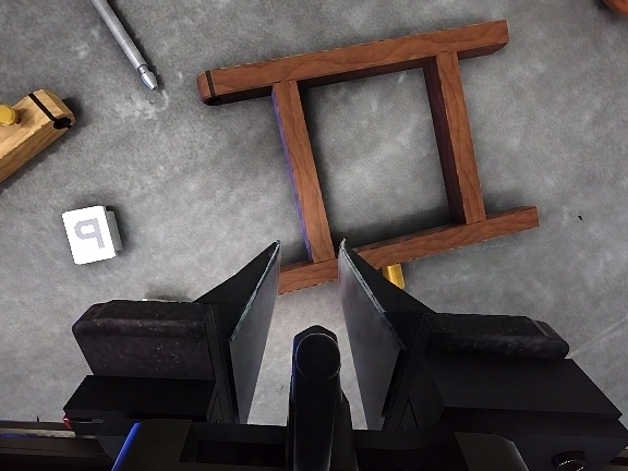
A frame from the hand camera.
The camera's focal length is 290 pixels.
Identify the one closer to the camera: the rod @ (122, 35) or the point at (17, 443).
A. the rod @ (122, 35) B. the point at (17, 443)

B

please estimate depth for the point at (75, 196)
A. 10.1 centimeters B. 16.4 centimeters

B

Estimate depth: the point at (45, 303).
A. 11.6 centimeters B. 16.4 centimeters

B

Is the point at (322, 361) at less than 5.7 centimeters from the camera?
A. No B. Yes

B

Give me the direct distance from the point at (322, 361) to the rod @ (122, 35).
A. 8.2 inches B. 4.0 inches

A

